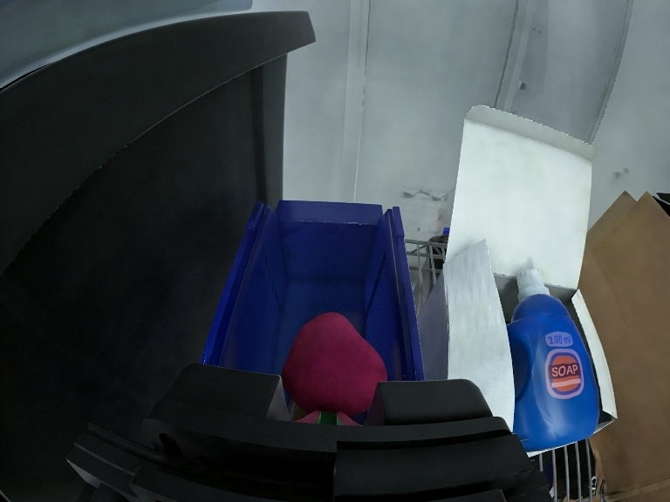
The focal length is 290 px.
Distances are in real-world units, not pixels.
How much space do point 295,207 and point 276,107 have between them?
11.9 centimetres

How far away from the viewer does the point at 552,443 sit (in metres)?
0.105

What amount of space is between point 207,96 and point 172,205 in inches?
3.22

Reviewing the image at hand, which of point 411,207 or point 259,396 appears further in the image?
point 411,207

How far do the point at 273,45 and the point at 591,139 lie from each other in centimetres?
111.5

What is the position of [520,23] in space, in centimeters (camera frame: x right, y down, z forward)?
(51.4, -63.0, 50.5)

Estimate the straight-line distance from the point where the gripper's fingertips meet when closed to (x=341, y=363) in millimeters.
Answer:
32

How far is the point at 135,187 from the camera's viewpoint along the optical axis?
129 millimetres

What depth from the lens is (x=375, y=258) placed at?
0.976 feet

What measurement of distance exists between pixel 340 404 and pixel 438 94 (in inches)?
33.09

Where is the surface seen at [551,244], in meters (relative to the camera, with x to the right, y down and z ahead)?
(0.182, -0.005, 0.195)

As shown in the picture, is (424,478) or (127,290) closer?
(424,478)

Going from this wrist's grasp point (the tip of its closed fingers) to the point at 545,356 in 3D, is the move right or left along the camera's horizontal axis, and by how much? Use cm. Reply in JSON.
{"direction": "right", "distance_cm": 13.0}

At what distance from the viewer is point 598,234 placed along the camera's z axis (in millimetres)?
268

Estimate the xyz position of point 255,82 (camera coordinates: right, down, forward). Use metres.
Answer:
(-0.075, -0.159, 0.234)

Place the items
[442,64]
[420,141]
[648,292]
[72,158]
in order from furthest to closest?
[420,141], [442,64], [648,292], [72,158]

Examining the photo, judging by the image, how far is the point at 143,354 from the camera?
0.513ft

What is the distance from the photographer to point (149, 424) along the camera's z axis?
0.108 feet

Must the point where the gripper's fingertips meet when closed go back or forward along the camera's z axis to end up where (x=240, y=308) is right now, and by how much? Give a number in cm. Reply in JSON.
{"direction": "forward", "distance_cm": 5.4}

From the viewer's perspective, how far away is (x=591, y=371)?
0.122 meters

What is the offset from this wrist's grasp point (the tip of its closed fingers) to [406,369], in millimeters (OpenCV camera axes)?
(47, -20, 18)

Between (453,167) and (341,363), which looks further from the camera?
(453,167)

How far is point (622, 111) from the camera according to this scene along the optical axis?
51.1 cm

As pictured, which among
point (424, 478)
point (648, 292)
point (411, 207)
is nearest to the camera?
point (424, 478)

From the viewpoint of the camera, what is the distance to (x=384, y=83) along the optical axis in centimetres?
71.3

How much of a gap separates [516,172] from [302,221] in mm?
216

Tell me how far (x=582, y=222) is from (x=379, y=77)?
2.280ft
